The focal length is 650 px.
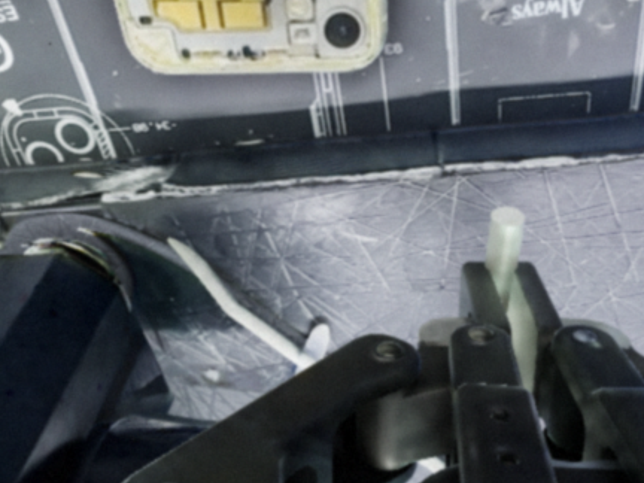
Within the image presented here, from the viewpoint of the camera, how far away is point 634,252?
187mm

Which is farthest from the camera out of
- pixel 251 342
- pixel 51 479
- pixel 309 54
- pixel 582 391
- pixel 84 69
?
pixel 251 342

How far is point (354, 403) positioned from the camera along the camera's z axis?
0.358ft

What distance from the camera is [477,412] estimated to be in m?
0.095

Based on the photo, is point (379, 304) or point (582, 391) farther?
point (379, 304)

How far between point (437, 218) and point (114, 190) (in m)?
0.097

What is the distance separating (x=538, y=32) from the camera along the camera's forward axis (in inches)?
6.99

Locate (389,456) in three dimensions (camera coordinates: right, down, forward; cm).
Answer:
(1.3, 3.9, 12.1)

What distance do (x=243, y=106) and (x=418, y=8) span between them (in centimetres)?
6.2

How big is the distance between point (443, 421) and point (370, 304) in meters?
0.092

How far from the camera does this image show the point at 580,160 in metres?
0.171

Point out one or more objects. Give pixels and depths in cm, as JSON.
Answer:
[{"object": "white cable", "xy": [276, 343], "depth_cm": 21.6}, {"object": "long thin rod", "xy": [506, 228], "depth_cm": 14.8}]

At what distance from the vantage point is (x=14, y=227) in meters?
0.210

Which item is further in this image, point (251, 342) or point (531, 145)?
point (251, 342)

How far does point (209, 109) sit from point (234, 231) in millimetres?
40

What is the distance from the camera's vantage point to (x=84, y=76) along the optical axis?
0.671 feet

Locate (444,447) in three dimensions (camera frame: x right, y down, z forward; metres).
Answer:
(0.023, 0.039, 0.124)

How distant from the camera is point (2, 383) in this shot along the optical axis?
0.511 feet
